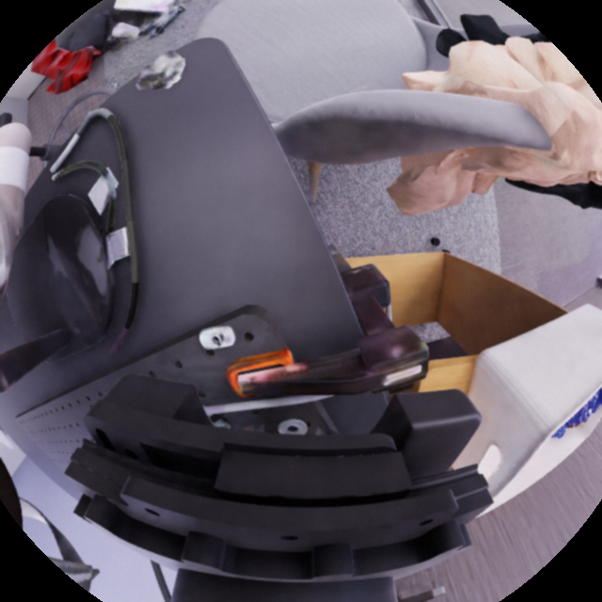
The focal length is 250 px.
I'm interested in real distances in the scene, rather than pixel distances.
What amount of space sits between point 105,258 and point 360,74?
18.69 inches

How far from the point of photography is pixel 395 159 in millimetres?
774

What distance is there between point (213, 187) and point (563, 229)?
177.0 centimetres

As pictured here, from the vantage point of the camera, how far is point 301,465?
0.03 metres

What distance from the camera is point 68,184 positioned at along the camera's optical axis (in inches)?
3.89

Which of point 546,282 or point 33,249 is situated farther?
point 546,282

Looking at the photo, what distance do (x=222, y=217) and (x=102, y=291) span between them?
0.09m

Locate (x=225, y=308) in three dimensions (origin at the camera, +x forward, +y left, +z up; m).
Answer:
(0.133, 0.042, -0.004)

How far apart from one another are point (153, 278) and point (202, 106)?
9.8 cm

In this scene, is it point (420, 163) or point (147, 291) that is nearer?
point (147, 291)

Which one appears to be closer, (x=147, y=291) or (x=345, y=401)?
(x=147, y=291)

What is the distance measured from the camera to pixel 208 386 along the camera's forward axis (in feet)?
0.46

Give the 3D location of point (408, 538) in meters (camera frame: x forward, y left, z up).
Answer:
(0.026, -0.019, -0.042)

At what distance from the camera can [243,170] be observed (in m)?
0.11

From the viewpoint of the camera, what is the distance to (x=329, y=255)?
4.84 inches

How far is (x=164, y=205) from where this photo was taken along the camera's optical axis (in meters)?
0.11

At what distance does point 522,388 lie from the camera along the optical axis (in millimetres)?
191
